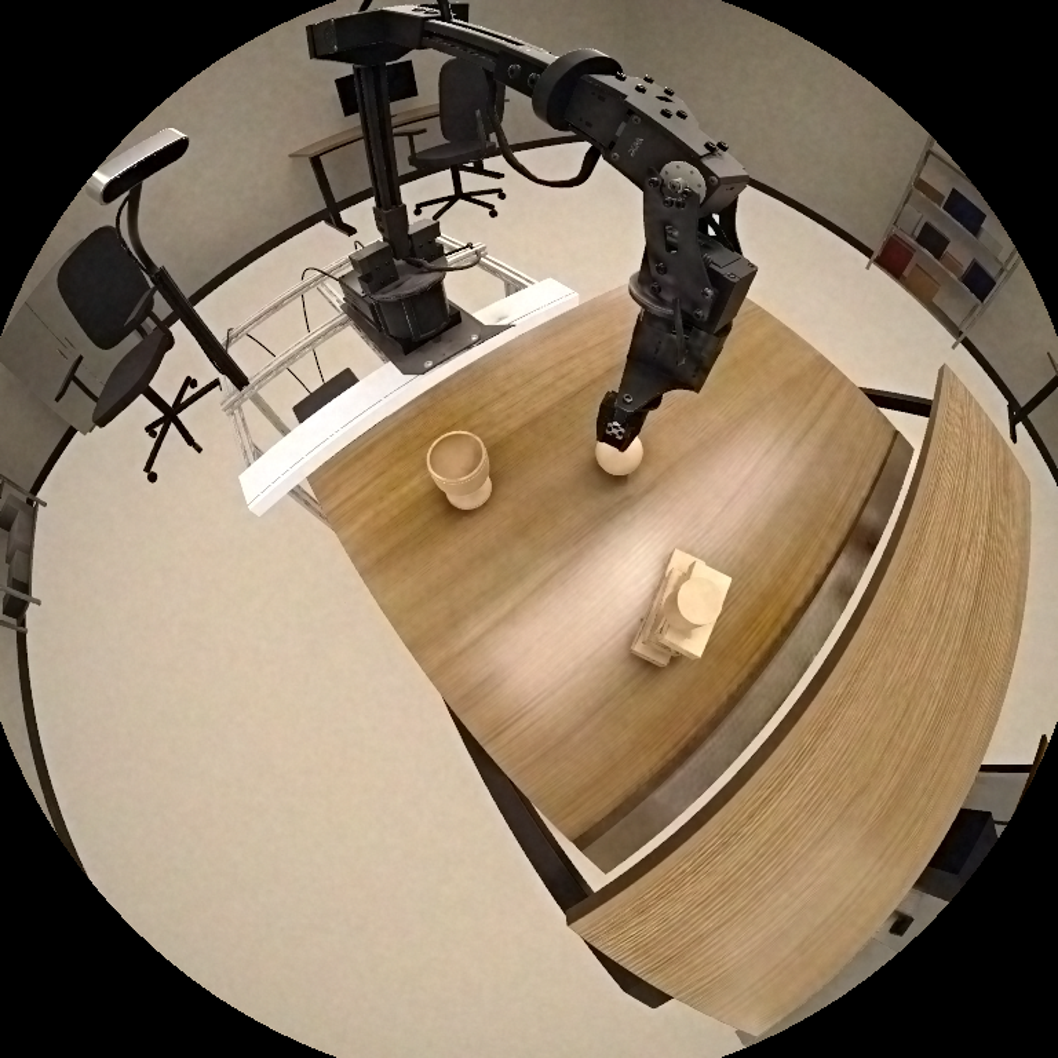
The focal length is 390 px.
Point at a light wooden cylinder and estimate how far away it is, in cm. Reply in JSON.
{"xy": [688, 613], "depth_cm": 20.8}
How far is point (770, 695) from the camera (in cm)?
26.0
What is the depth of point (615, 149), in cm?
10.3
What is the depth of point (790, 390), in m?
0.377
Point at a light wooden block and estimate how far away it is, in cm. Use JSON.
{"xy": [683, 641], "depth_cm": 23.0}
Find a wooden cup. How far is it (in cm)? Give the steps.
Pixel: (463, 484)
Endpoints: (436, 483), (487, 457)
Apparent span = √((487 - 436)² + (483 - 457)²) = 57 px
Real span ≈ 4.4 cm
Distance = focal length · real span / apparent span = 390 · 4.4 / 57 = 30.1 cm
